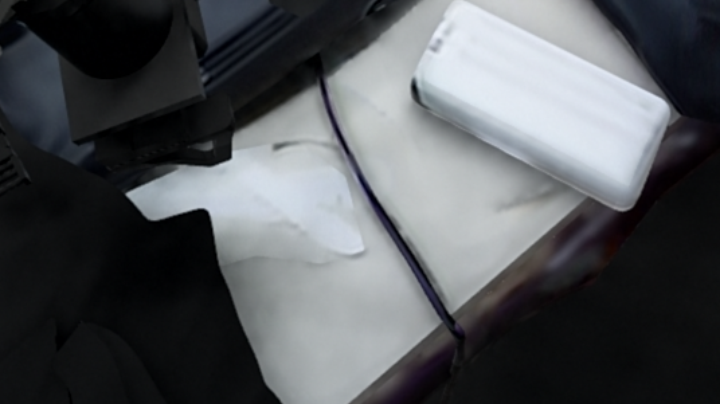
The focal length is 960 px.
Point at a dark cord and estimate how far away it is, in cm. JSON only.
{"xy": [336, 128], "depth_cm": 59.3}
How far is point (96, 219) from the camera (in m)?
0.520
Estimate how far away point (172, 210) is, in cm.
58.1
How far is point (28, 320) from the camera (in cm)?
49.0
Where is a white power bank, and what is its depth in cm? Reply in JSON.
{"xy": [567, 132], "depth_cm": 56.7}
